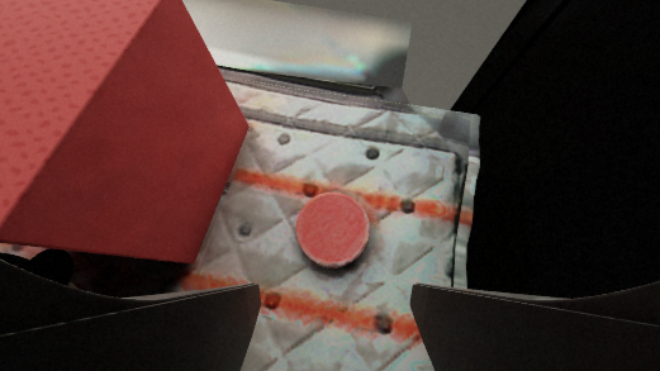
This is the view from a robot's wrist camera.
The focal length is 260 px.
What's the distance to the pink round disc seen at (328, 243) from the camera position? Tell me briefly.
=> 150 mm, roughly.
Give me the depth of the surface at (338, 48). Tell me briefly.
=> About 240 mm from the camera.
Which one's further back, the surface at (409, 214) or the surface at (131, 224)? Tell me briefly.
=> The surface at (409, 214) is further.
